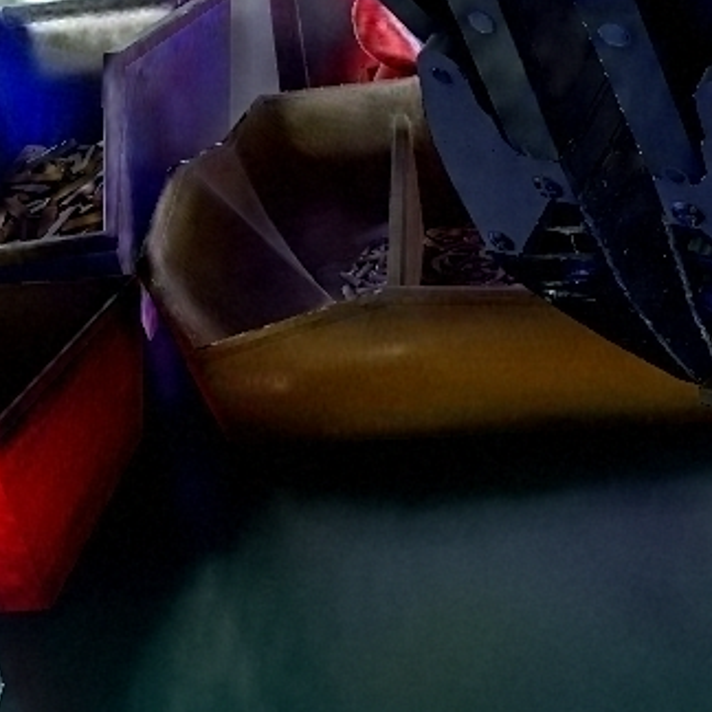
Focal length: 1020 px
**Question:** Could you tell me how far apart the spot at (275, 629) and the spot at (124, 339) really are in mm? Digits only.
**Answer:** 94

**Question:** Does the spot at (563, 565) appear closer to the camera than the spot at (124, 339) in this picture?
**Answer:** yes

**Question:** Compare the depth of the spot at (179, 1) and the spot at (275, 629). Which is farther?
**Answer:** spot at (179, 1)

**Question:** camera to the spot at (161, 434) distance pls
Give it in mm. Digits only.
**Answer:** 319

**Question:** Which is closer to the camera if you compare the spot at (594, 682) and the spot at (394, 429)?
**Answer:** spot at (594, 682)

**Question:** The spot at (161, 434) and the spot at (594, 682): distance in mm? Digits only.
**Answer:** 155

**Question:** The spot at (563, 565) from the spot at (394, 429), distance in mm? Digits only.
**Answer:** 70

